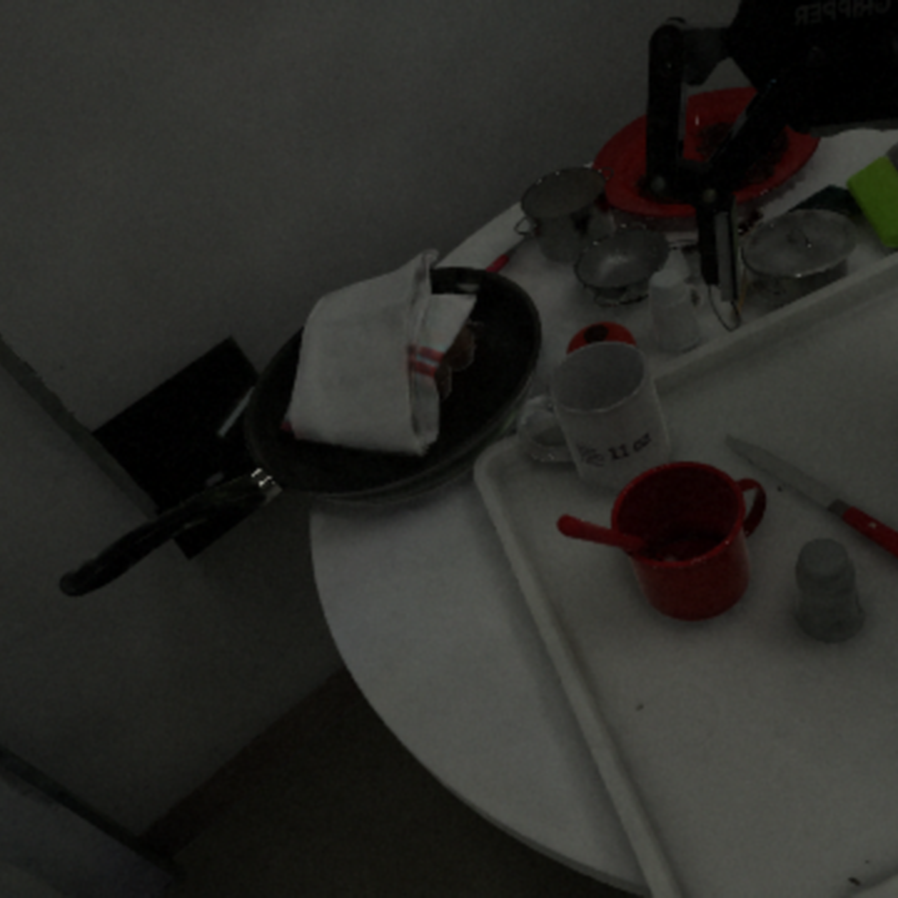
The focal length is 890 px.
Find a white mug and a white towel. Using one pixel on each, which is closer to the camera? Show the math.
White mug: at (629, 445), depth ≈ 69.6 cm
White towel: at (382, 347), depth ≈ 84.6 cm
Depths: 69.6 < 84.6
Closer: white mug
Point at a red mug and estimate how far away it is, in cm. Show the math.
Pixel: (697, 490)
Opposite edges: (665, 615), (698, 461)
Size in pixels = √((698 - 665)² + (615 - 461)²) = 157 px
Real size ≈ 11.1 cm
Depth = focal length × real size / size in pixels = 890 × 11.1 / 157 = 62.9 cm
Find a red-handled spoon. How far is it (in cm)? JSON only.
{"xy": [697, 550], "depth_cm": 66.0}
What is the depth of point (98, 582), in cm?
76.5
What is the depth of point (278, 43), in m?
0.986
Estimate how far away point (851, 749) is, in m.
0.540
